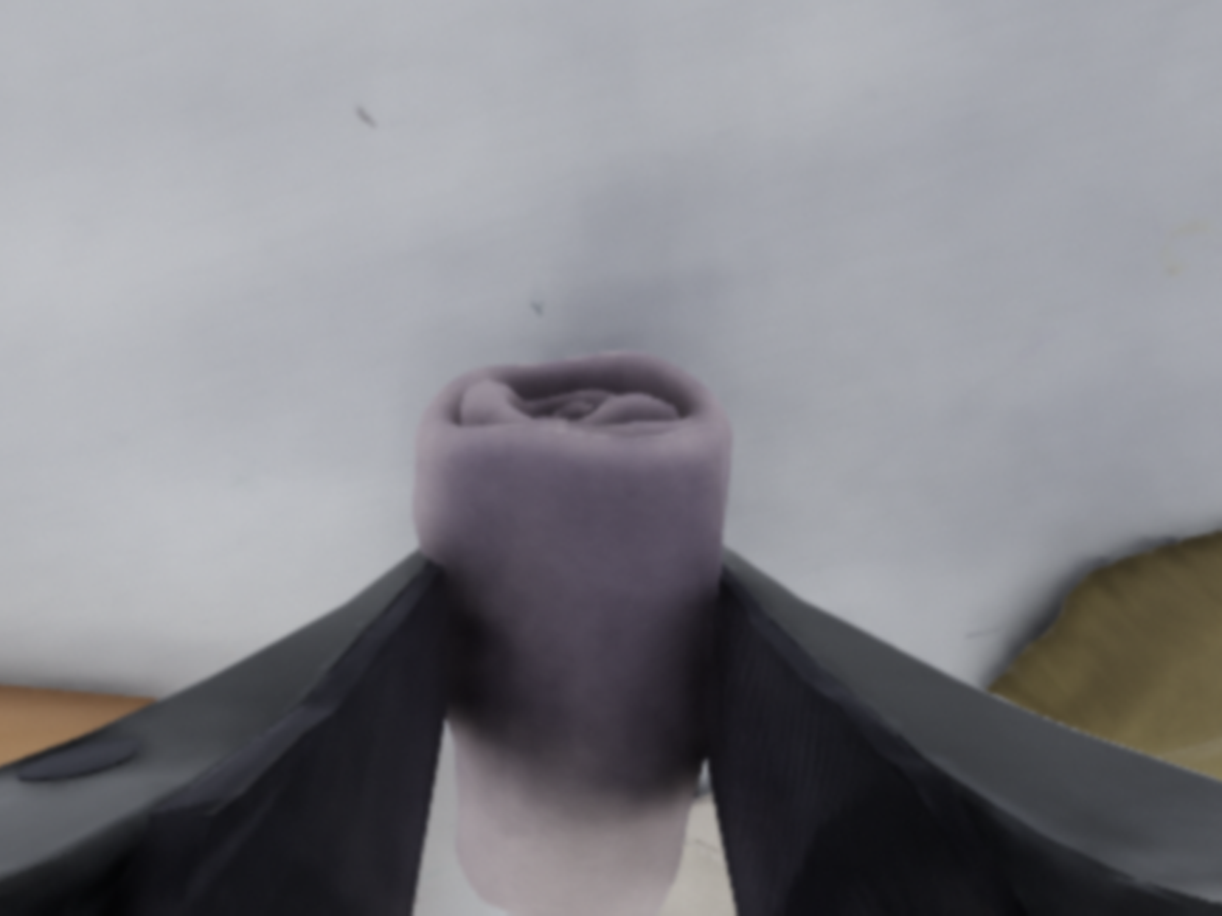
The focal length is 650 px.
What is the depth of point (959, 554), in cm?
17.4
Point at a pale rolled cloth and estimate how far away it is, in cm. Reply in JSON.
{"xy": [554, 805], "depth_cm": 9.8}
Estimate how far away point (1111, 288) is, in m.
0.148
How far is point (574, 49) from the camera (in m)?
0.128
